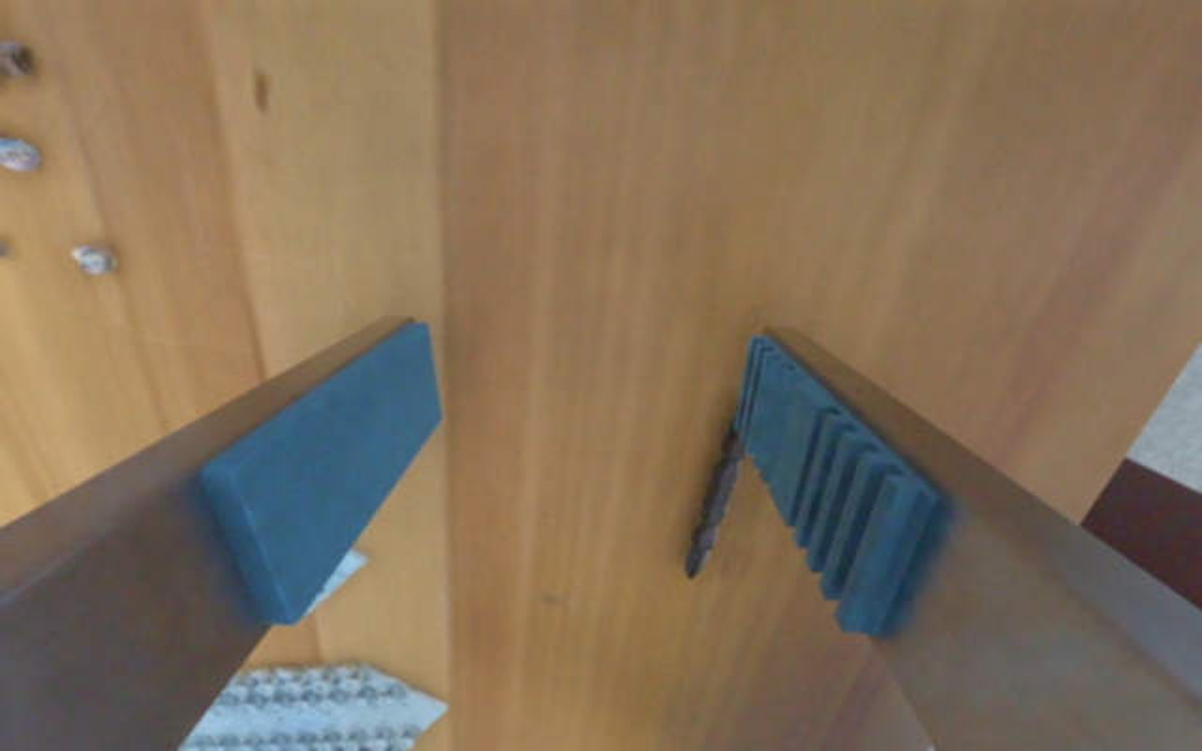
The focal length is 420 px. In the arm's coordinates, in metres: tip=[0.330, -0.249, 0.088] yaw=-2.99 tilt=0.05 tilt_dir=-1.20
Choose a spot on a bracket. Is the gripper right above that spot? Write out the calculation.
Bracket: at (389, 725)
Going straight down, the gripper lands at: (592, 342)
Gap right in the picture ≈ -0.075 m
Gap up in the picture ≈ -0.154 m
Picture right, in the arm's axes = (cos(yaw), sin(yaw)) = (cos(-2.99), sin(-2.99)) = (-0.989, -0.151)
Picture up, in the arm's axes = (-sin(yaw), cos(yaw)) = (0.151, -0.989)
Move = gap right × picture right + gap up × picture up = -0.075 × (-0.989, -0.151) + (-0.154) × (0.151, -0.989) = (0.051, 0.164) m
Goal = tip + move = (0.330, -0.249) + (0.051, 0.164) = (0.381, -0.085) m
Length of the move = √(0.051² + 0.164²) = 0.172 m
Lined up (within 0.02 m)? 0.172 ≥ 0.02, so no
